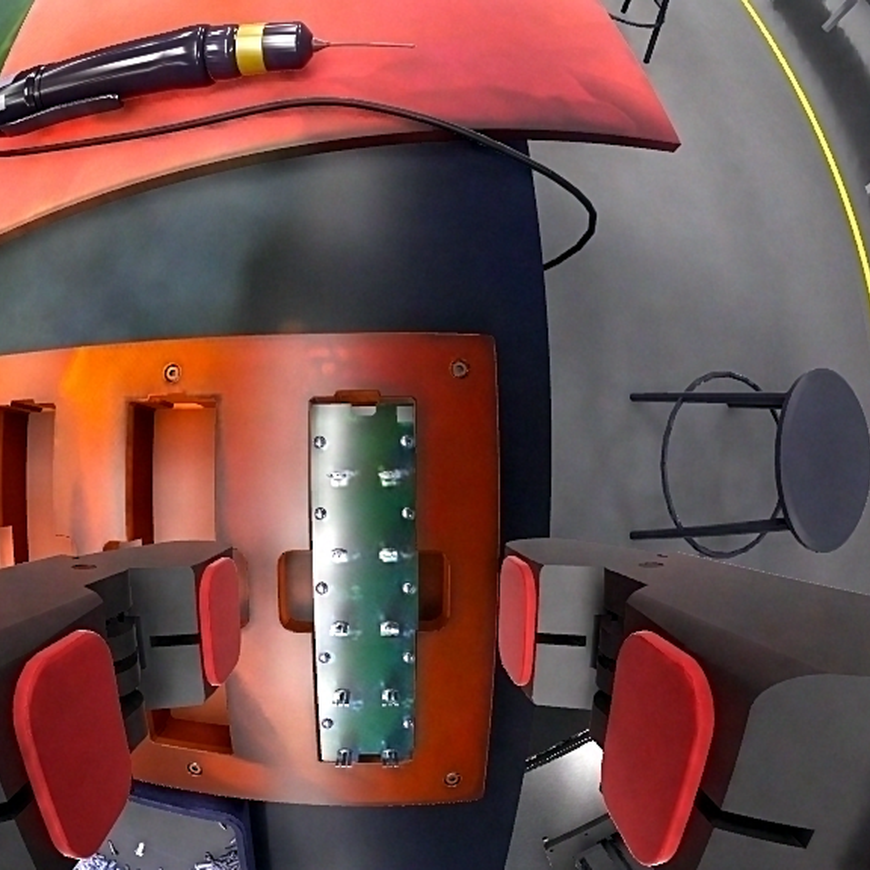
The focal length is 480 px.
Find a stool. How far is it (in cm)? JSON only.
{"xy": [832, 458], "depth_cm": 52.4}
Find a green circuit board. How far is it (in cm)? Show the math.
Location: (364, 497)
Edge pixels: (314, 586), (418, 584)
Size in the image = sqrt((418 - 314)^2 + (586 - 584)^2) = 104 px
Actual size: about 4.2 cm
Depth = focal length * actual size / size in the image = 480 * 4.2 / 104 = 19.4 cm
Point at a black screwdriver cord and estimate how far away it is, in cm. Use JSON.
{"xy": [360, 103], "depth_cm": 21.6}
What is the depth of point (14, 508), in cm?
19.8
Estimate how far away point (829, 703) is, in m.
0.026
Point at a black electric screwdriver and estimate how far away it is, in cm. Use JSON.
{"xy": [180, 65], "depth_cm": 19.2}
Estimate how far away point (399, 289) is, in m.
0.226
